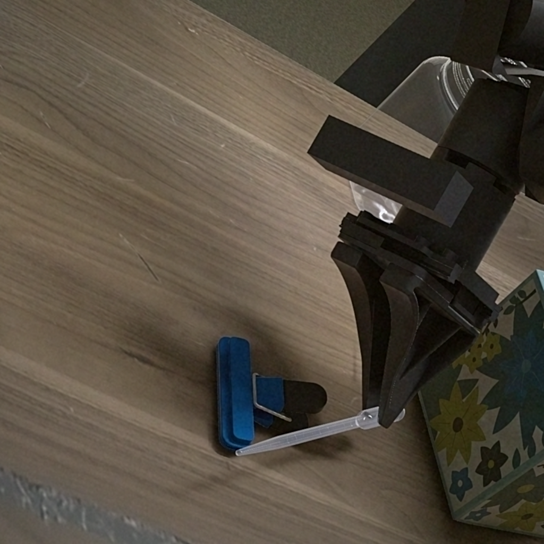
Q1. What is the depth value of the clear plastic pipette @ (364, 418)? Tell me briefly.
A1. About 1063 millimetres from the camera.

Q2. How far is it from the clear plastic pipette @ (364, 418) over to the spot at (473, 542)? Tell me briefly.
A2. About 124 millimetres, straight-line.

Q3. Along the viewing direction, how far away is the spot at (8, 376)? Tell me briefly.
A3. The camera is 963 millimetres from the spot at (8, 376).

Q4. Next, the distance between the spot at (343, 399) and the spot at (8, 376). Tell me briefly.
A4. It's about 249 millimetres.

Q5. In the actual world, the spot at (170, 297) is how far from the spot at (347, 234)? Tell me briefly.
A5. They're about 126 millimetres apart.

Q6. Taking 2000 millimetres as the threshold, is the spot at (473, 542) beyond it from the camera?
A6. no

Q7. Depth estimate for the spot at (343, 399), please. Tell me briefly.
A7. That's 1125 millimetres.

